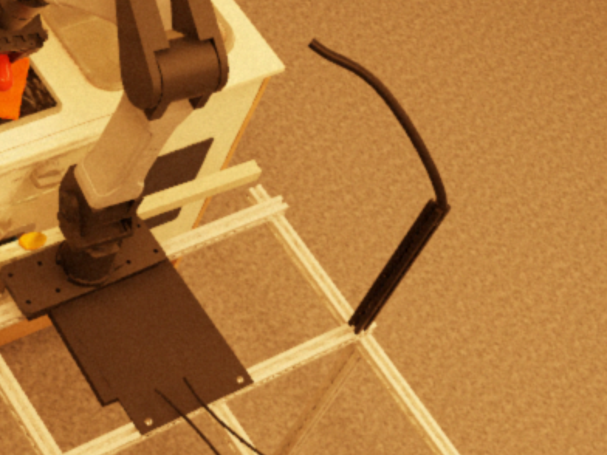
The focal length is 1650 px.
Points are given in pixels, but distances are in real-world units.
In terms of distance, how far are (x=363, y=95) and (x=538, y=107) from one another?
38.0cm

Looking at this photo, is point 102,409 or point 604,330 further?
point 604,330

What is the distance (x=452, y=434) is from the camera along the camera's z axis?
2791 millimetres

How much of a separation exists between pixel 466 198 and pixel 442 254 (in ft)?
0.51

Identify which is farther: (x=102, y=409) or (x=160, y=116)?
(x=102, y=409)

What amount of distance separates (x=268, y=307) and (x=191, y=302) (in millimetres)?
860

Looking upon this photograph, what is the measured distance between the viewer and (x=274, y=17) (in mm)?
3231

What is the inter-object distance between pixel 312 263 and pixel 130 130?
0.46 m

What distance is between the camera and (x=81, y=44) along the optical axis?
2233mm

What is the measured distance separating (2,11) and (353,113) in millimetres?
1345

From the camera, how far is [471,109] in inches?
128.49

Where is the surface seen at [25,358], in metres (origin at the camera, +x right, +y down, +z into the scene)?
(-0.440, 0.208, 2.596)

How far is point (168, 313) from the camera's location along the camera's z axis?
1941mm

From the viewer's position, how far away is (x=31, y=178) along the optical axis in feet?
6.79

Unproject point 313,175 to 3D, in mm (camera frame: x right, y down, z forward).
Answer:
(18, -95, 3025)

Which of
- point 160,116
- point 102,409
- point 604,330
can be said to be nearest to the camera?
point 160,116

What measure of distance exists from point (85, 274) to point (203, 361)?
17.1cm

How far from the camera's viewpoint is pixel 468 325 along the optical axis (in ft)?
9.65

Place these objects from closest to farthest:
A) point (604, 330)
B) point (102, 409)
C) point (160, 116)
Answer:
point (160, 116) → point (102, 409) → point (604, 330)

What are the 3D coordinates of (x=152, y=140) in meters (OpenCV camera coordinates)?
(-0.155, -0.090, 1.697)

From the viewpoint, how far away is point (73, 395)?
8.485ft

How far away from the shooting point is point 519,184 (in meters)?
3.19
